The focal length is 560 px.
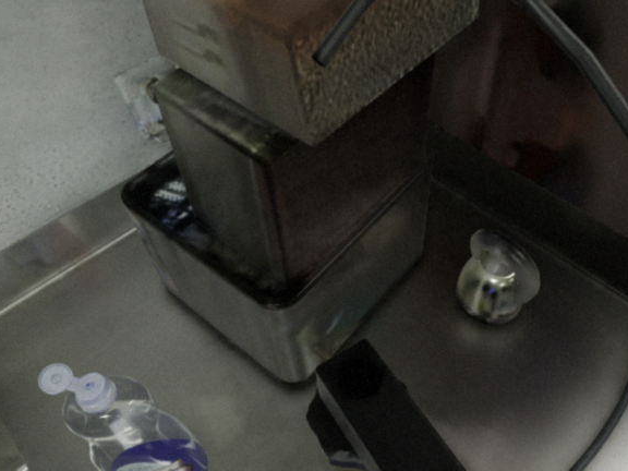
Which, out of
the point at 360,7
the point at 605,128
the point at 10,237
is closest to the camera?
the point at 360,7

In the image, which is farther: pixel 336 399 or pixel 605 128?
pixel 605 128

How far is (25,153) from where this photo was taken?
739 millimetres

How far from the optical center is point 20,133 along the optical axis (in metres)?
0.720

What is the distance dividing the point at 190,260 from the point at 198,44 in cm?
26.3

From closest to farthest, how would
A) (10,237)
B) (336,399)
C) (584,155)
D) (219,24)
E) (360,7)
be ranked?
(360,7)
(336,399)
(219,24)
(584,155)
(10,237)

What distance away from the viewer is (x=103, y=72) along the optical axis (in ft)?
2.457

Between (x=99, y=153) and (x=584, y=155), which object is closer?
(x=584, y=155)

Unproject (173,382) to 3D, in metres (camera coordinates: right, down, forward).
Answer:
(-0.187, 0.196, 0.758)

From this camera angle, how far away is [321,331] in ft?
2.267

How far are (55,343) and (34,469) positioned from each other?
0.573 ft

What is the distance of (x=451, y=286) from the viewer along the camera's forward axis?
82.2 centimetres

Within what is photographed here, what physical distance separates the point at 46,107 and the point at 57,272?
10.82 inches

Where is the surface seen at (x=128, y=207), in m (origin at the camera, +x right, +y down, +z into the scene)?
(-0.228, -0.034, 0.696)

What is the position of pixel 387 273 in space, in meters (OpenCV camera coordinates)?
(0.102, 0.052, 0.776)

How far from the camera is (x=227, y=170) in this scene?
52.5 cm

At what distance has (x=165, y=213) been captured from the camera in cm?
68.3

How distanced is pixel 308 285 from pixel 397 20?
276 mm

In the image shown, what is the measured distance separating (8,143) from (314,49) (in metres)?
0.482

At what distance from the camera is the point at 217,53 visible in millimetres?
480

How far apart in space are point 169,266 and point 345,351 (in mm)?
598

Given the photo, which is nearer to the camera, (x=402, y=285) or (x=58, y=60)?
(x=58, y=60)

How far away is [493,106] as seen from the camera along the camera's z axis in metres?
0.783
